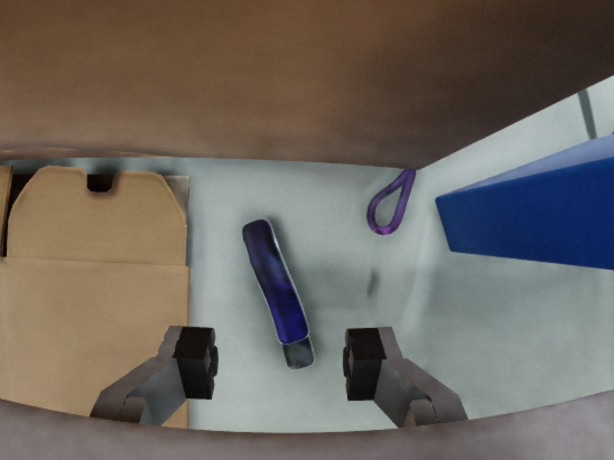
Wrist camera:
In this picture, how far from the camera is the small purple cutter near (294, 334)? Round it. Reply in plain English.
=> Measured from the camera, the small purple cutter near (294, 334) is 20 cm away.
What's the spatial distance between the surface at (262, 109) and the small purple cutter near (294, 334)? Round it. Reply in plain English.
=> The distance of the surface at (262, 109) from the small purple cutter near (294, 334) is about 12 cm.
What's the distance from my viewpoint to the surface at (349, 47)? Round it. Reply in plain English.
=> The distance between the lens and the surface at (349, 47) is 8 cm.
Does the surface at (262, 109) appear deeper in the image than the surface at (31, 245)? Write 1 for yes and 0 for no.
=> 0
Okay, the surface at (212, 423) versus the surface at (146, 116): which one's closer to the camera? Reply in plain English.
=> Looking at the surface at (212, 423) and the surface at (146, 116), the camera sits closer to the surface at (146, 116).
what depth is the surface at (541, 321) at
Round it. Reply in plain English.
=> Measured from the camera, the surface at (541, 321) is 22 cm away.
